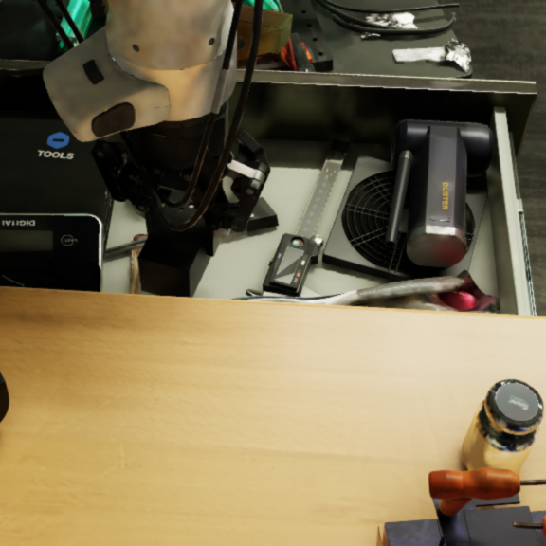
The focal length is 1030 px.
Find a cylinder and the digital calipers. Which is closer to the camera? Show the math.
Cylinder: at (486, 444), depth: about 59.2 cm
Digital calipers: at (291, 256), depth: about 90.3 cm
Comparison: 59.2 < 90.3
Closer: cylinder
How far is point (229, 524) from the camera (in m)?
0.60
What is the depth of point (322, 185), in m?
0.97
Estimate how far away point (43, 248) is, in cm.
88.1
